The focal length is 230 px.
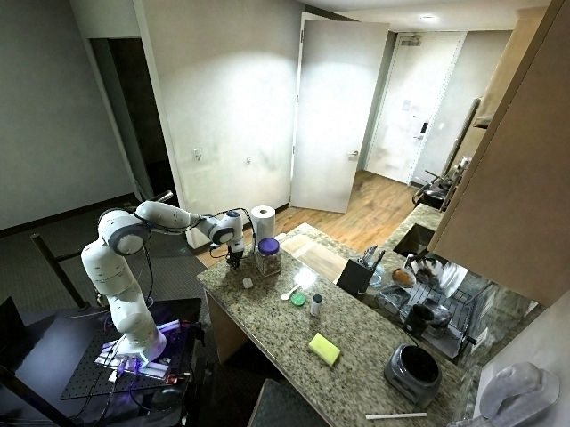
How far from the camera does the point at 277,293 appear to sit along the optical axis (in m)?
1.198

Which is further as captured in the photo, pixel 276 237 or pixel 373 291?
pixel 276 237

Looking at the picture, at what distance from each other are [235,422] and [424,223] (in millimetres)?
2043

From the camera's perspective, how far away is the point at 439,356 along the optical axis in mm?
975

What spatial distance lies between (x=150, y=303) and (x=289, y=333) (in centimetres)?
87.6

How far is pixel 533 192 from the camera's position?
0.582 m

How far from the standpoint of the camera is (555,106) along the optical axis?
51.0 cm

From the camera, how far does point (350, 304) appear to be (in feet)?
3.815

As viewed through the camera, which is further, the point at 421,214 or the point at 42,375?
the point at 421,214

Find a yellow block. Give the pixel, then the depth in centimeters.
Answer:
(326, 349), 95.4 centimeters

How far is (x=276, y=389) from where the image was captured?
3.716 feet

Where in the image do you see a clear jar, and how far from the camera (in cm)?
[267,269], 125.3 cm

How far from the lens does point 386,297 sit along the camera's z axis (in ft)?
4.057

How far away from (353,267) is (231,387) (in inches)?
50.23

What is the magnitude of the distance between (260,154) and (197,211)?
3.306 ft

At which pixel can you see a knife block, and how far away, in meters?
(357, 271), 1.255 meters

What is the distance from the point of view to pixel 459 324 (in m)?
1.223

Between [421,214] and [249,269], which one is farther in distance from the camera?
[421,214]

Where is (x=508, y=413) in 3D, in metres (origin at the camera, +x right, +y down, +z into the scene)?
(0.500, 0.446, 0.521)

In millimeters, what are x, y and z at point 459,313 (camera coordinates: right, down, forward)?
(953, 549, 1278)
